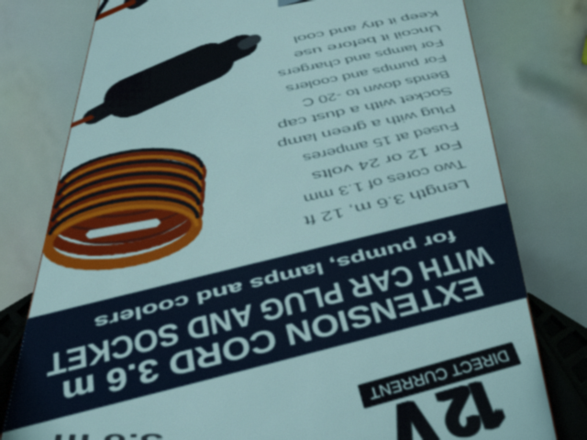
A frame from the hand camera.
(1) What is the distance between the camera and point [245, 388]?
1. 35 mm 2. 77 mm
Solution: 2.
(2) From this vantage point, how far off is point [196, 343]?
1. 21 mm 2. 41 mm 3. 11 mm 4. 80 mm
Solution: 4.
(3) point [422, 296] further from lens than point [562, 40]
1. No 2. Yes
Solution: 1.
